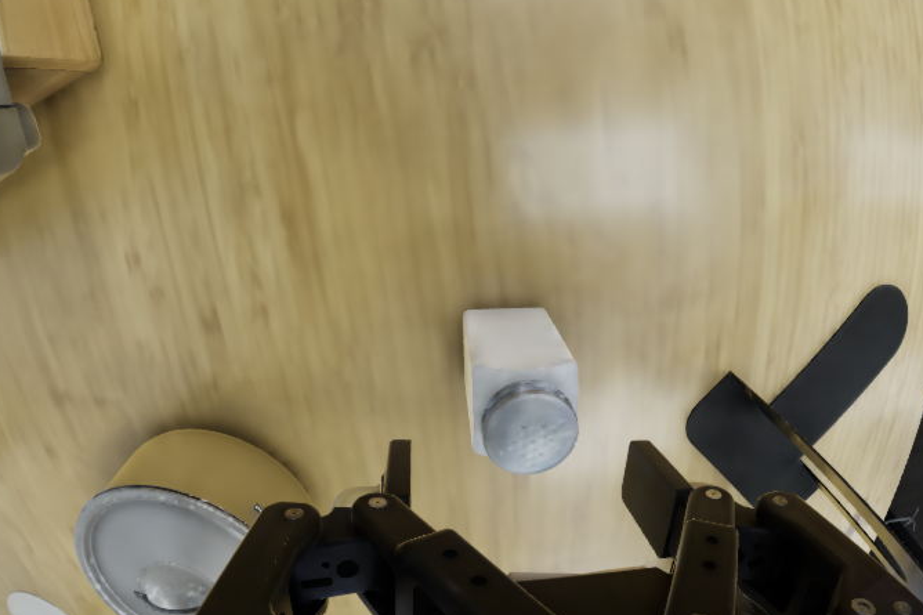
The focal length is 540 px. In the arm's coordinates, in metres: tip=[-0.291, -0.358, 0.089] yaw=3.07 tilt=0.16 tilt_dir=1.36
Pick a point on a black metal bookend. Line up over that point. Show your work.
Black metal bookend: pixel (809, 404)
Where the gripper would land: (498, 373)
Offset right in the picture ≈ 0.169 m
Offset up in the picture ≈ -0.012 m
Picture right, in the arm's axes = (cos(yaw), sin(yaw)) = (cos(3.07), sin(3.07)) = (-0.997, 0.072)
Picture up, in the arm's axes = (-sin(yaw), cos(yaw)) = (-0.072, -0.997)
Move = offset right × picture right + offset up × picture up = 0.169 × (-0.997, 0.072) + (-0.012) × (-0.072, -0.997) = (-0.168, 0.024) m
Goal = tip + move = (-0.291, -0.358) + (-0.168, 0.024) = (-0.459, -0.334) m
Distance to move = √((-0.168)² + 0.024²) = 0.170 m
Lined up to begin with (within 0.02 m)? 0.170 ≥ 0.02, so no
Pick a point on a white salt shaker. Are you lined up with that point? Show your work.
White salt shaker: pixel (535, 343)
Where the gripper would land: (498, 373)
Offset right in the picture ≈ 0.007 m
Offset up in the picture ≈ 0.030 m
Picture right, in the arm's axes = (cos(yaw), sin(yaw)) = (cos(3.07), sin(3.07)) = (-0.997, 0.072)
Picture up, in the arm's axes = (-sin(yaw), cos(yaw)) = (-0.072, -0.997)
Move = offset right × picture right + offset up × picture up = 0.007 × (-0.997, 0.072) + 0.030 × (-0.072, -0.997) = (-0.009, -0.029) m
Goal = tip + move = (-0.291, -0.358) + (-0.009, -0.029) = (-0.300, -0.387) m
Distance to move = √((-0.009)² + (-0.029)²) = 0.030 m
Lined up (within 0.02 m)? 0.030 ≥ 0.02, so no
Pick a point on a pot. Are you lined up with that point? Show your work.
Pot: pixel (230, 465)
Where the gripper would land: (498, 373)
Offset right in the picture ≈ -0.117 m
Offset up in the picture ≈ -0.034 m
Picture right, in the arm's axes = (cos(yaw), sin(yaw)) = (cos(3.07), sin(3.07)) = (-0.997, 0.072)
Picture up, in the arm's axes = (-sin(yaw), cos(yaw)) = (-0.072, -0.997)
Move = offset right × picture right + offset up × picture up = -0.117 × (-0.997, 0.072) + (-0.034) × (-0.072, -0.997) = (0.119, 0.025) m
Goal = tip + move = (-0.291, -0.358) + (0.119, 0.025) = (-0.172, -0.333) m
Distance to move = √(0.119² + 0.025²) = 0.122 m
Lined up (within 0.02 m)? 0.122 ≥ 0.02, so no
